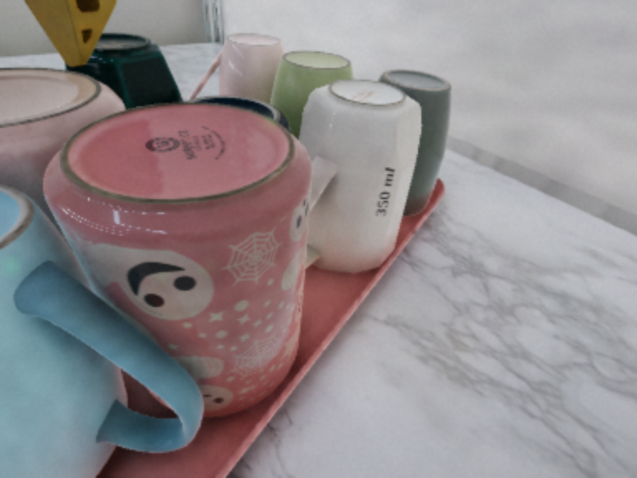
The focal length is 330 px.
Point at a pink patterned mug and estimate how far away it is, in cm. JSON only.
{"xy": [173, 185], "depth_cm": 9.6}
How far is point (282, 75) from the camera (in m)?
0.26
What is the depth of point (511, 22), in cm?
35.0
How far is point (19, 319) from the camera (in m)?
0.09
